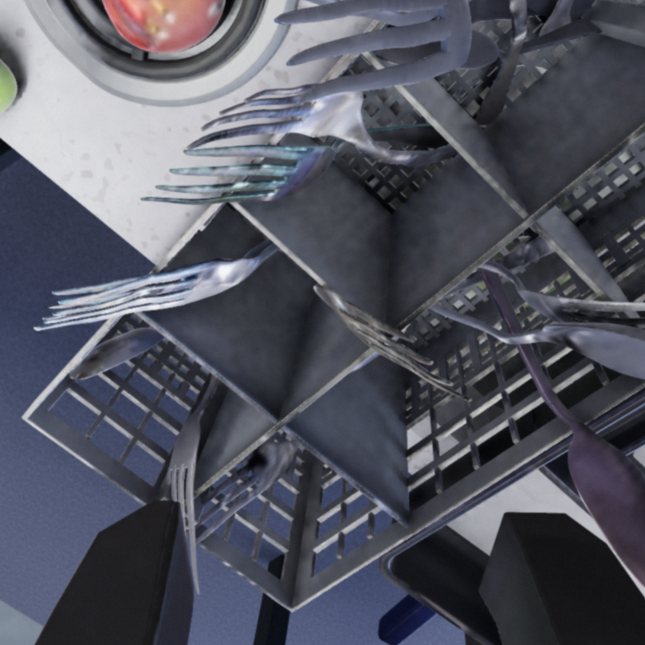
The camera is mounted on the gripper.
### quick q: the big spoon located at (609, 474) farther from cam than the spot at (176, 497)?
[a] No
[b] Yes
a

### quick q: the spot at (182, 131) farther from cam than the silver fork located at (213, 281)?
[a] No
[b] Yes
b

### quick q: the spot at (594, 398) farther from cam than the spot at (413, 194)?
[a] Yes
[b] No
b

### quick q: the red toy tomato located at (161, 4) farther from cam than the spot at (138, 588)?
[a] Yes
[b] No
a

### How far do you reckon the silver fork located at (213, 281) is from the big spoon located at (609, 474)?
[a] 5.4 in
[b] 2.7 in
a

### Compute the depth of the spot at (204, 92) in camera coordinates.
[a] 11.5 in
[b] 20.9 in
a

